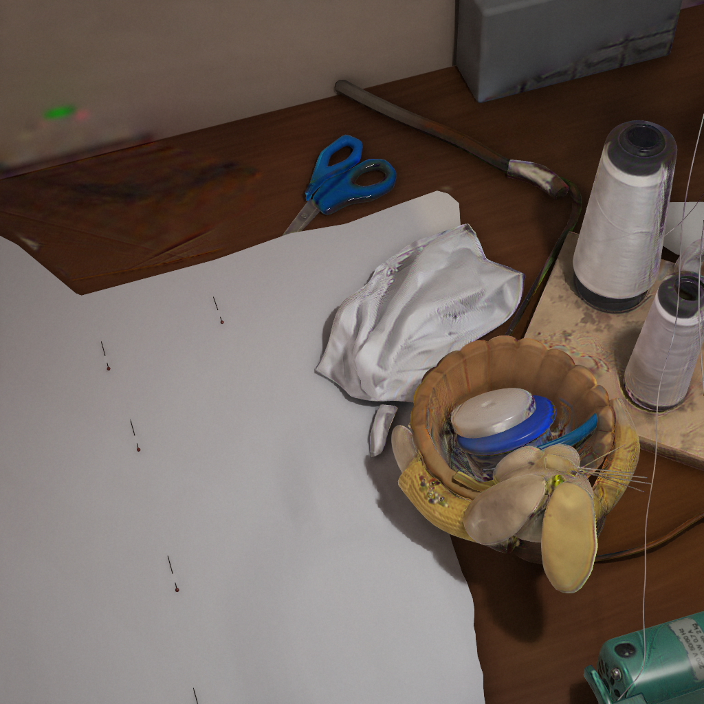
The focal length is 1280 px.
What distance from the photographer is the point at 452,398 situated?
968 millimetres

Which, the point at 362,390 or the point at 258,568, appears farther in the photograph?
the point at 362,390

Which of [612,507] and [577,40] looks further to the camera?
[577,40]

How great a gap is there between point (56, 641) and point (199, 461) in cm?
17.3

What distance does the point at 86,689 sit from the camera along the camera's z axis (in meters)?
0.890

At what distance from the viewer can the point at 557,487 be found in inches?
32.71

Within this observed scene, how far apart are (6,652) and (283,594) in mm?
200

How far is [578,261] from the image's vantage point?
1.034 meters

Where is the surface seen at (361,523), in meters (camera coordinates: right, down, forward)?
(0.007, 0.127, 0.947)

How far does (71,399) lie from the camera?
1.032 meters

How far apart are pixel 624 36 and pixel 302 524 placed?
1.903ft

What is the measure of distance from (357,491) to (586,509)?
0.666 ft

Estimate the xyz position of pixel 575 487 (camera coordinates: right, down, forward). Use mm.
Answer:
(144, 88, 827)

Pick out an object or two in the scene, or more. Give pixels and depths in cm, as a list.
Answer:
- power cord (537,177): 114.9 cm
- white disc (500,417): 93.1 cm
- basket decoration (541,496): 82.9 cm
- blue scissors (341,181): 115.6 cm
- crumpled white cloth (413,302): 103.3 cm
- white thread cone (606,280): 101.8 cm

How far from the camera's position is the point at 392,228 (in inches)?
44.49

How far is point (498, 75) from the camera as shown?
1.200 m

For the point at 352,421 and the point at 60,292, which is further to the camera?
the point at 60,292

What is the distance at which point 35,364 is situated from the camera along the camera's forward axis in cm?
105.4
